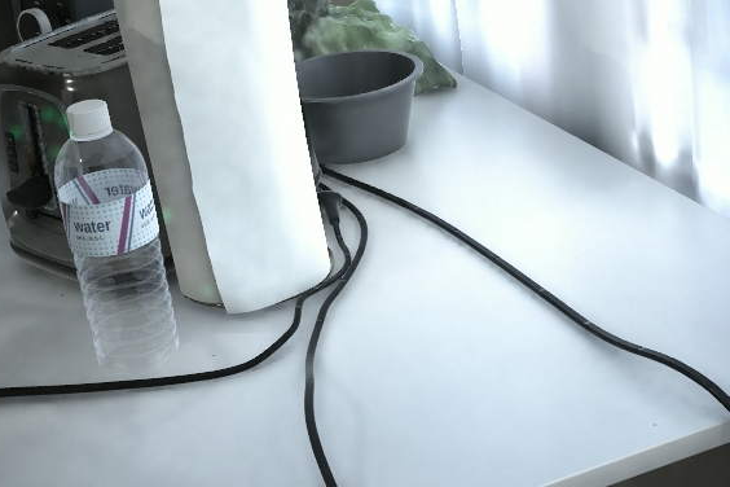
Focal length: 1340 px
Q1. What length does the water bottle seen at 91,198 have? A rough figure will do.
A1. Estimated 17 cm.

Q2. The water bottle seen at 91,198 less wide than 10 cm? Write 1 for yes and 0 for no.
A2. 1

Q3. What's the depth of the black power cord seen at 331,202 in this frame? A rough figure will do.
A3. The camera is 115 cm from the black power cord seen at 331,202.

